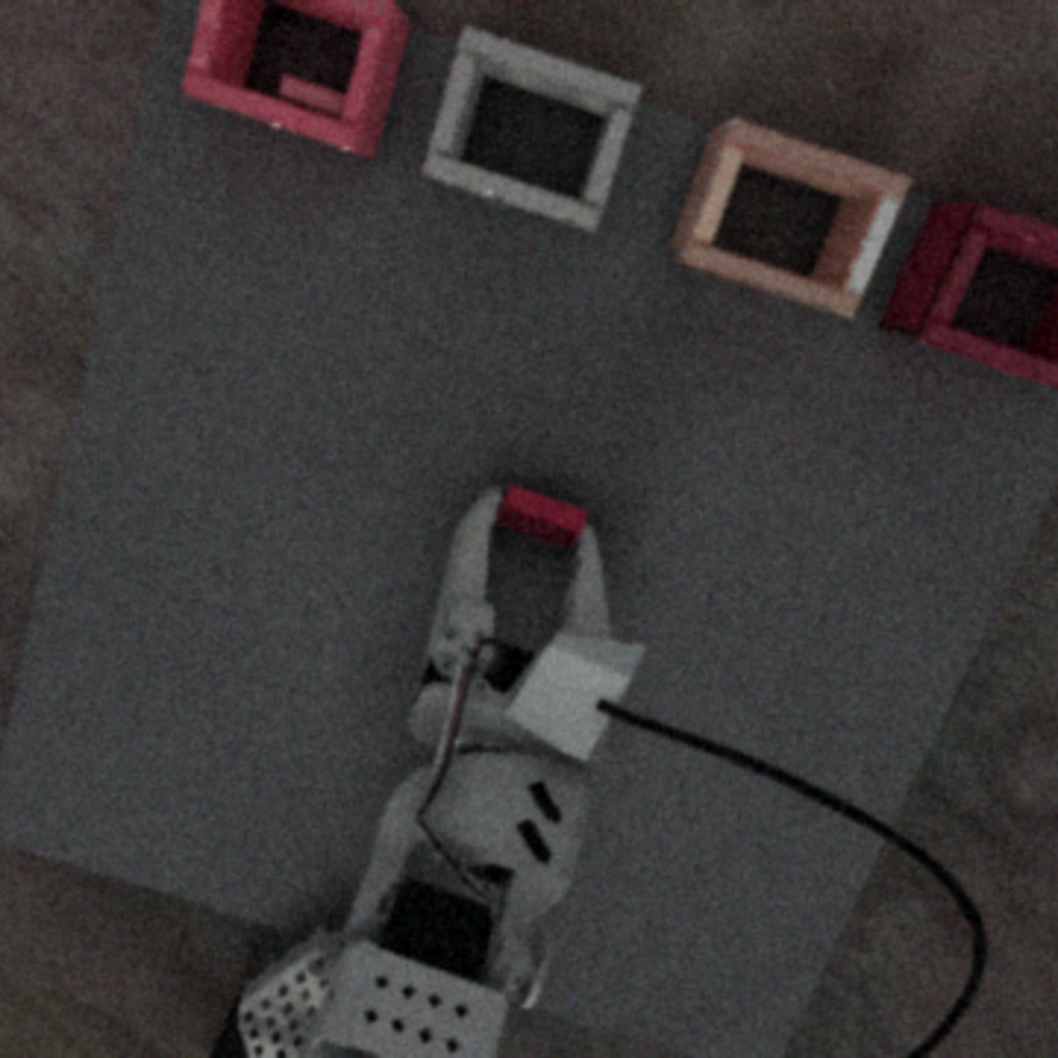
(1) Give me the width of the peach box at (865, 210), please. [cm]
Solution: My estimate is 6.7 centimetres.
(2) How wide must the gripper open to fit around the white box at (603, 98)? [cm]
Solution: My estimate is 6.1 centimetres.
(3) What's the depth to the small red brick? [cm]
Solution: 43.0 centimetres.
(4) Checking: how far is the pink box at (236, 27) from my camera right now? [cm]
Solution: That's 38.0 centimetres.
